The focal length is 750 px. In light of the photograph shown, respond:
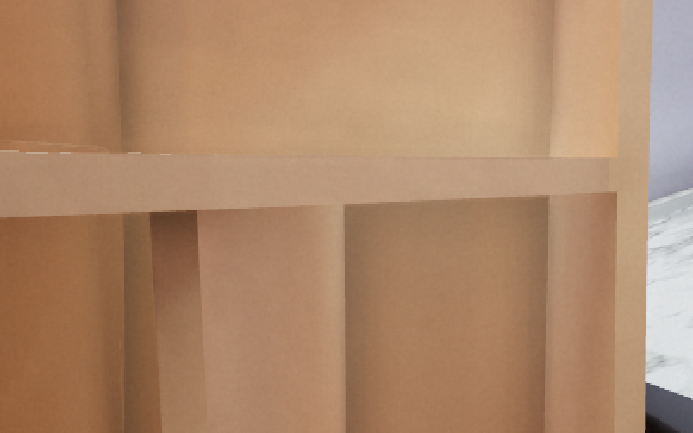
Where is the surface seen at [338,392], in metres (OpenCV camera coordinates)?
(-0.001, 0.023, 0.097)

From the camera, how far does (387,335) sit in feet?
0.336

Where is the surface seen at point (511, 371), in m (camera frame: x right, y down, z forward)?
(0.022, 0.021, 0.101)

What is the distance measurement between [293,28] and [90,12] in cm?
2.6

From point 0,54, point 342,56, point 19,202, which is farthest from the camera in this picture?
point 342,56

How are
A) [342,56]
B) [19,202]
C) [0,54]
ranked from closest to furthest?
[19,202]
[0,54]
[342,56]

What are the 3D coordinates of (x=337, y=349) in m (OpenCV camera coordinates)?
(-0.001, 0.017, 0.095)

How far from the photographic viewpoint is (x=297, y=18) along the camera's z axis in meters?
0.101

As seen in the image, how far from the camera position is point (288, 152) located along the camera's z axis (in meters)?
0.102

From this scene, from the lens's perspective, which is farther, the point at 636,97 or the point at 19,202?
the point at 636,97

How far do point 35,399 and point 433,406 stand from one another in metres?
0.049

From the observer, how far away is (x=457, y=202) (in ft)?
0.328

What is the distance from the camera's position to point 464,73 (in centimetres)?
9.9

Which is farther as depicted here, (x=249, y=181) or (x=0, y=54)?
(x=0, y=54)

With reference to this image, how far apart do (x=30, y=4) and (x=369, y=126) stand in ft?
0.137

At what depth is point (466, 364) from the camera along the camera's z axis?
0.101 meters

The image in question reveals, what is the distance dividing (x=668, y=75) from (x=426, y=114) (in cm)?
56.6

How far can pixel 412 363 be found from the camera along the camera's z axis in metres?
0.102

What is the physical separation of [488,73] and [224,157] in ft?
0.217

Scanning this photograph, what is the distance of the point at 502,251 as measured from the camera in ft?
0.327

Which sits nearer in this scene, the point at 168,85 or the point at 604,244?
the point at 604,244

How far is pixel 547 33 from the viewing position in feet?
0.319
